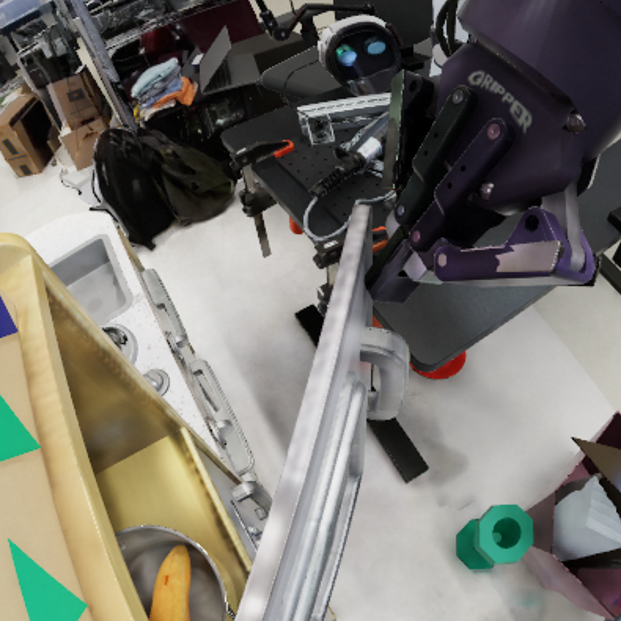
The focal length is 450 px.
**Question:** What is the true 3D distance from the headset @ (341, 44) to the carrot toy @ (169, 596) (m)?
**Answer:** Just about 0.884 meters.

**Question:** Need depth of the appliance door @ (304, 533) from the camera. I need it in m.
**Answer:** It's about 0.160 meters away.

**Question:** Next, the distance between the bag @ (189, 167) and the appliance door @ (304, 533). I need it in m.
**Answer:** That's roughly 1.534 meters.

